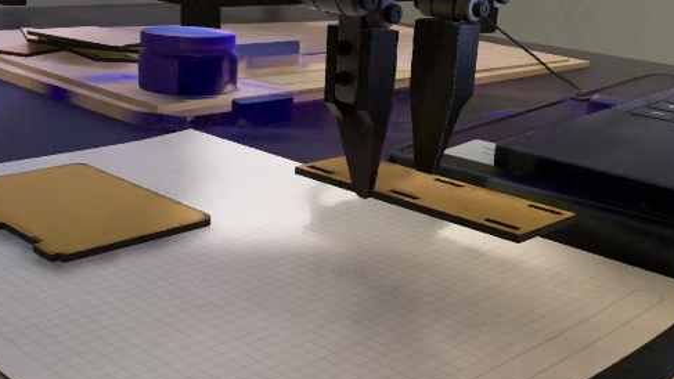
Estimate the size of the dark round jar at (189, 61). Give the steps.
Real size ~ 6.1 cm
Edges: (138, 61), (237, 61)
Apparent size = 237 - 138 = 99 px
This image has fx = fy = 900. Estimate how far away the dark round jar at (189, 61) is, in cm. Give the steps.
Distance = focal length * real size / apparent size = 900 * 6.1 / 99 = 55.5 cm
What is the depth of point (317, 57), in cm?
74.5
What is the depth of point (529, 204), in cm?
31.2
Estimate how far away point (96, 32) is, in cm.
69.8
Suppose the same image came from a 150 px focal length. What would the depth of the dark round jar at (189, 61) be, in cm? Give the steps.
Distance = focal length * real size / apparent size = 150 * 6.1 / 99 = 9.2 cm
